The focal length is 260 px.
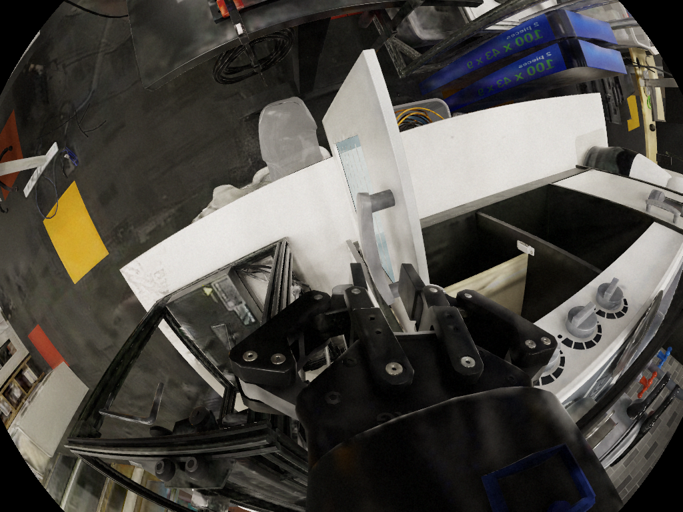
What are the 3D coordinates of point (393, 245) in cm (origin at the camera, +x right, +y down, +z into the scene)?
(4.8, -0.9, 23.6)

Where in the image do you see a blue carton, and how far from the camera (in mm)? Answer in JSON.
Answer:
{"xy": [515, 79], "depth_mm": 646}

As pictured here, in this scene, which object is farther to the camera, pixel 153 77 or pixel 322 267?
pixel 322 267

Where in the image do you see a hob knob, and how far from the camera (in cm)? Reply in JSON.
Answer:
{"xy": [575, 325], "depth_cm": 18.7}

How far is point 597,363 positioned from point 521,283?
318 millimetres

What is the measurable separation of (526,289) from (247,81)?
1.50 metres

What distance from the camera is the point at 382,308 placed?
348mm

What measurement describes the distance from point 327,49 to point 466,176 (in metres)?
1.13

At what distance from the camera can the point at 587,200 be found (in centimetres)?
42.9

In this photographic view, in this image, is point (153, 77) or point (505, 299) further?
point (505, 299)

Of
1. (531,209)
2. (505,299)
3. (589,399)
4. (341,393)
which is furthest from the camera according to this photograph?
(531,209)

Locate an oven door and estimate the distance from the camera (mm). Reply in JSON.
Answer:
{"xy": [379, 156], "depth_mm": 178}

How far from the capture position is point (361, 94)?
0.526 feet

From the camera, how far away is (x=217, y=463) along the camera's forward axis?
0.509ft

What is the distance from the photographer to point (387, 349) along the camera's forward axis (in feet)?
0.26

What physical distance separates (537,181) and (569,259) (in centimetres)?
47.3

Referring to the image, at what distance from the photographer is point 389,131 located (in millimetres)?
142

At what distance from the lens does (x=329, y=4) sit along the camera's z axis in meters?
0.25

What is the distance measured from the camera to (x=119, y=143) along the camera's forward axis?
1077 mm

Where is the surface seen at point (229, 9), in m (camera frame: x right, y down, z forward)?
(-0.145, -0.321, 0.206)
